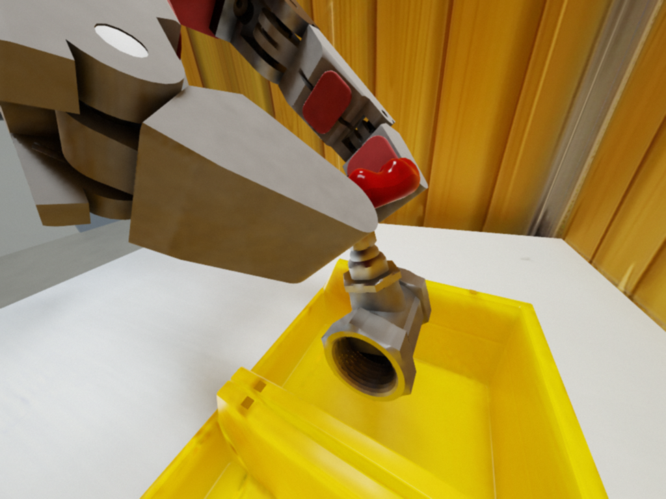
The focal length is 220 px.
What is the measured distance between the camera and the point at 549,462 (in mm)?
84

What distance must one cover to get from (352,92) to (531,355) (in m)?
0.171

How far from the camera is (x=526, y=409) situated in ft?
0.354

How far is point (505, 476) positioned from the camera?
0.115 meters

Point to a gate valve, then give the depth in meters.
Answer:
(385, 316), 0.101 meters

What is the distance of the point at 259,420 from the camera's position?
8.9cm

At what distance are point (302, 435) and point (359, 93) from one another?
6.58 inches

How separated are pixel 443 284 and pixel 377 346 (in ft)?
0.314

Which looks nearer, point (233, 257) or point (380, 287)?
point (233, 257)

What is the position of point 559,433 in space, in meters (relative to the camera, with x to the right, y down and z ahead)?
(0.084, 0.068, 0.082)

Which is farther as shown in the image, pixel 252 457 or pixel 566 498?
pixel 252 457

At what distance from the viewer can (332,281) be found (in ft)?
0.674

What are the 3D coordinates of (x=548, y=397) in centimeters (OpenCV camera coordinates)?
(9.0, 6.2, 9.3)

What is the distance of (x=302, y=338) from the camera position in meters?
0.198

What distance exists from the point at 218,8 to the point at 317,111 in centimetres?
7.0

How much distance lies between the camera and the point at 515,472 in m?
0.106

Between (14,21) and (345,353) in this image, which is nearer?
(14,21)

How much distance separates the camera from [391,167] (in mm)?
78
